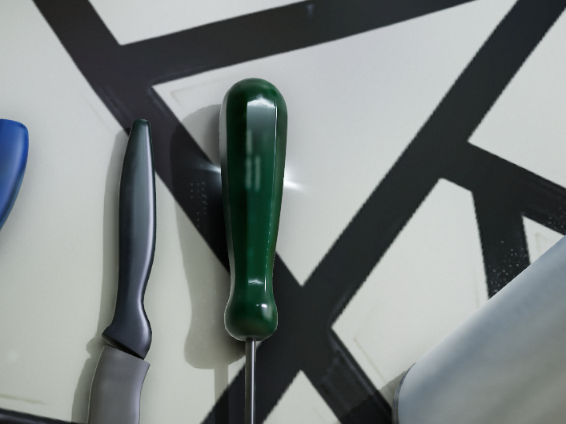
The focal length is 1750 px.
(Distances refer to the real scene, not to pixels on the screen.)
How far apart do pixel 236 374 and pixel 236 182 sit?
6.6 centimetres

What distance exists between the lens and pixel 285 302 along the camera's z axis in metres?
0.61

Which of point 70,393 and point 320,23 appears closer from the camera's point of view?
point 70,393

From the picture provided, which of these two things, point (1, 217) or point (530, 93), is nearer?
point (1, 217)

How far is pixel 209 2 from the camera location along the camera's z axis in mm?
647

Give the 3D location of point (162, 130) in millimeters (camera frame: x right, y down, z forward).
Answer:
(-43, -29, 624)

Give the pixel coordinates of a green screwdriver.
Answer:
[254,118]

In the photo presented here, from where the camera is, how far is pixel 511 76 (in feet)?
2.20

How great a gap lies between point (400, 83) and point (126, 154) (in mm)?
112

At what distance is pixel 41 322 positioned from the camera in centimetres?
58.7

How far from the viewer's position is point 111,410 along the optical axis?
57.5 cm

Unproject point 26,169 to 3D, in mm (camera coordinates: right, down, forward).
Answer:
(-89, -15, 605)

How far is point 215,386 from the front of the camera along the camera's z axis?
23.43 inches

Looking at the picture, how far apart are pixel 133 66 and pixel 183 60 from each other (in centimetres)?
1.9

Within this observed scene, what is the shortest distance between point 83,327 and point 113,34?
0.11m

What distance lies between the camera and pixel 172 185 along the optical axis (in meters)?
0.62

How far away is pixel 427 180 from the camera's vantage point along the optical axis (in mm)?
645

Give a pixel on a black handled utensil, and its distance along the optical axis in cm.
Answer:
[131, 343], 58.5 cm

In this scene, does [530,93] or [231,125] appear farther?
[530,93]
